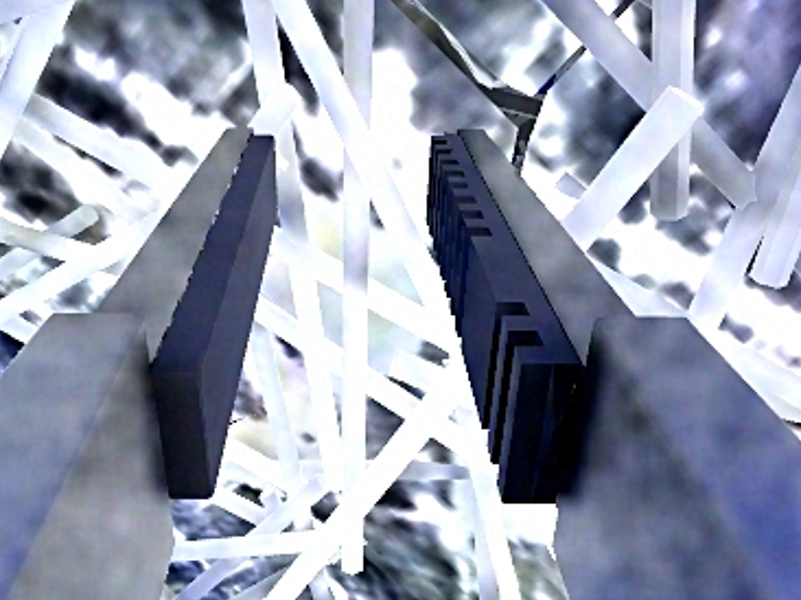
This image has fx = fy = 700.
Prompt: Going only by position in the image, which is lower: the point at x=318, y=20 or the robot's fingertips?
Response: the robot's fingertips

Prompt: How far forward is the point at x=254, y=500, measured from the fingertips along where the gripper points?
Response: 45 millimetres

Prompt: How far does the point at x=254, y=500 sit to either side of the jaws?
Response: 25 millimetres to the left

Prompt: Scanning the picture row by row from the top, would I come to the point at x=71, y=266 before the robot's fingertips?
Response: no

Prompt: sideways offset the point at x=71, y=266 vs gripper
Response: 49 millimetres to the left

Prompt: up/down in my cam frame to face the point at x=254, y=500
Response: down

